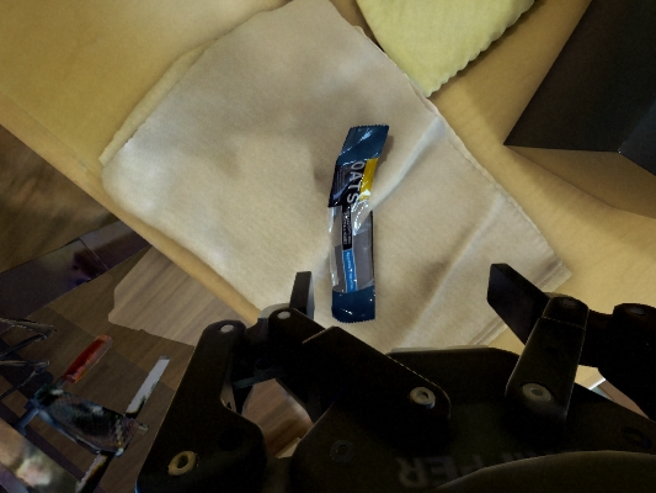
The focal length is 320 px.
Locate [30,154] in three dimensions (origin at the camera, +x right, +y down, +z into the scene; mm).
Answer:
(-888, -274, 994)

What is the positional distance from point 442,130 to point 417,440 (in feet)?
0.73

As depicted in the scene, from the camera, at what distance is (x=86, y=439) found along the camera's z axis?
36.2 centimetres

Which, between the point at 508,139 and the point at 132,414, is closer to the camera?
the point at 508,139

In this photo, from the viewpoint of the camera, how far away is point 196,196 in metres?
0.26

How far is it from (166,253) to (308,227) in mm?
129

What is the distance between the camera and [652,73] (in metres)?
0.15

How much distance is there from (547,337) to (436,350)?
1.17 inches

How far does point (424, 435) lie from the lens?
0.07m

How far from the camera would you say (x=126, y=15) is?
0.746 feet

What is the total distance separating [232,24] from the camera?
23.0 cm

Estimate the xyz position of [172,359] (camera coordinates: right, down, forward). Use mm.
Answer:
(-584, 426, 1243)

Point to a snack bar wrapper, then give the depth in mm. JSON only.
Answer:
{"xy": [347, 280], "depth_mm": 260}

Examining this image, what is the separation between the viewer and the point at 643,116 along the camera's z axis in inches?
5.90

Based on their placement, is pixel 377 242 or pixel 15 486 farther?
pixel 15 486

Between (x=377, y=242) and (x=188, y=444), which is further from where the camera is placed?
(x=377, y=242)

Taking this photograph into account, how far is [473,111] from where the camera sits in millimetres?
250

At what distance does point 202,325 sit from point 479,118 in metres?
1.17
